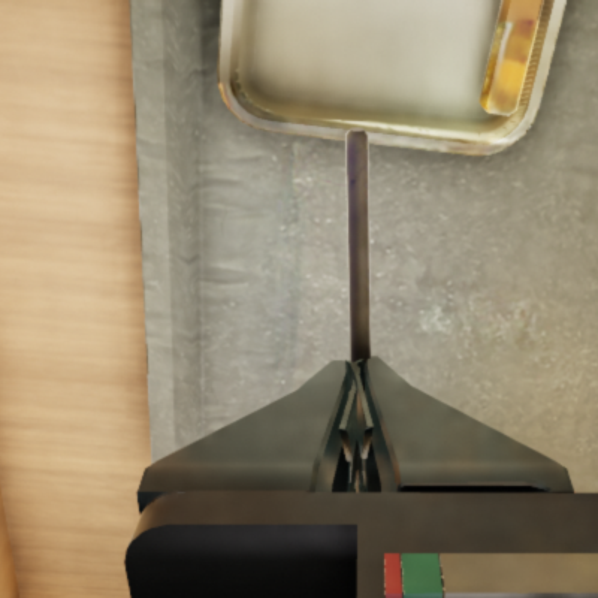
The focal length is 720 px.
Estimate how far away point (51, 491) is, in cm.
30.5
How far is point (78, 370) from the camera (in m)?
0.276
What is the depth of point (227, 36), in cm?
20.5
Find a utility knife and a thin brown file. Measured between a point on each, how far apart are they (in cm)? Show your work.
Utility knife: pixel (503, 59), depth ≈ 21.0 cm
Thin brown file: pixel (352, 169), depth ≈ 13.6 cm
Offset across the image ≈ 6.2 cm
Depth offset = 21.0 - 13.6 = 7.4 cm
Distance = √(offset across the image² + depth offset²) = √(6.2² + 7.4²) = 9.7 cm
